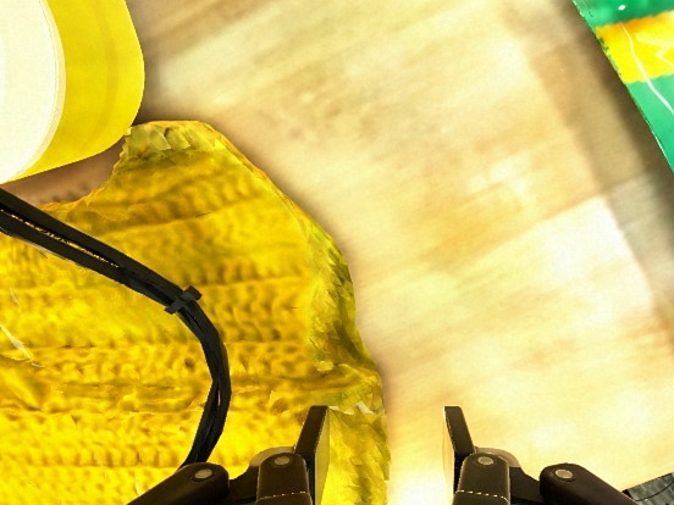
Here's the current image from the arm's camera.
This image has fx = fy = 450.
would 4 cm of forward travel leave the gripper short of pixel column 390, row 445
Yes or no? No.
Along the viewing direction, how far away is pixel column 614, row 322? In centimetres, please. 17.3 cm.
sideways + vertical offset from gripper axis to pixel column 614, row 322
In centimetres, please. 8.8 cm to the right, then 3.8 cm up.
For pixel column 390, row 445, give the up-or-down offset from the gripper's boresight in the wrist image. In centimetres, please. 1.7 cm down.
